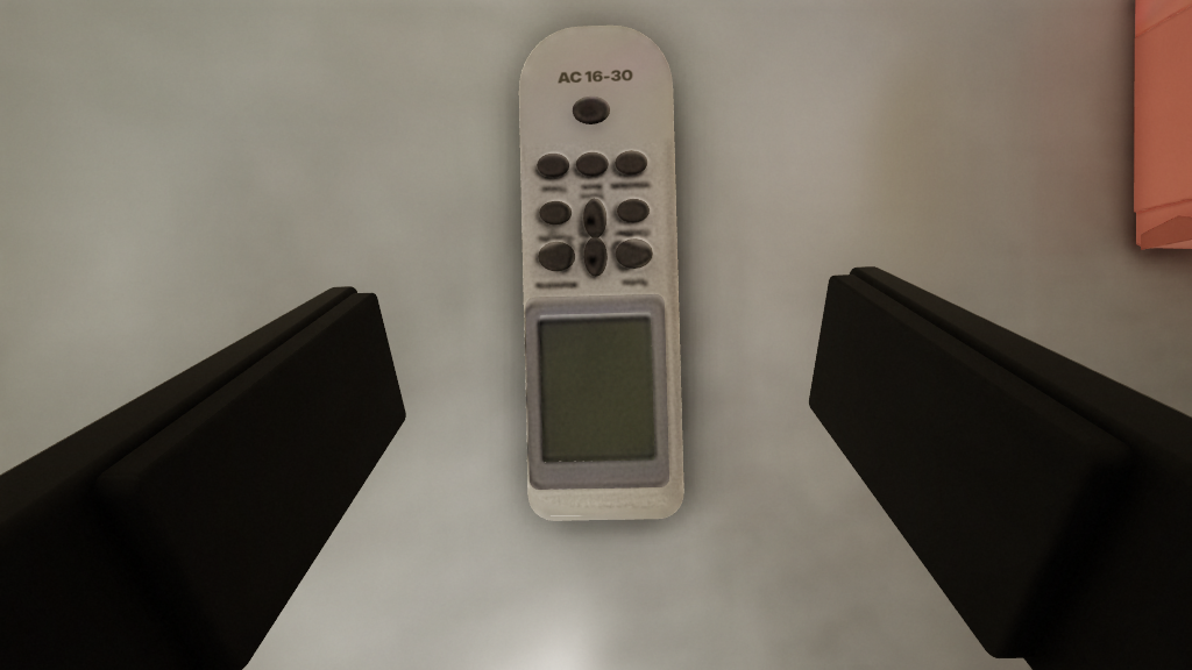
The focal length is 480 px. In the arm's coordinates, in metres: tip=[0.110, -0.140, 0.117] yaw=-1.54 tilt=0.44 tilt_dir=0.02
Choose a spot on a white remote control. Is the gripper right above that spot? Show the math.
White remote control: pixel (618, 398)
Spot straight below the gripper: (604, 347)
Offset right in the image: about 0.004 m
Offset up in the image: about -0.013 m
Image right, in the arm's axes = (cos(yaw), sin(yaw)) = (cos(-1.54), sin(-1.54)) = (0.031, -1.000)
Image up, in the arm's axes = (-sin(yaw), cos(yaw)) = (1.000, 0.031)
Move = offset right * image right + offset up * image up = 0.004 * (0.031, -1.000) + (-0.013) * (1.000, 0.031) = (-0.013, -0.004) m
Target = tip + move = (0.110, -0.140) + (-0.013, -0.004) = (0.097, -0.144) m
Length of the move = sqrt((-0.013)^2 + (-0.004)^2) = 0.014 m
Lined up (within 0.02 m)? 0.014 < 0.02, so yes
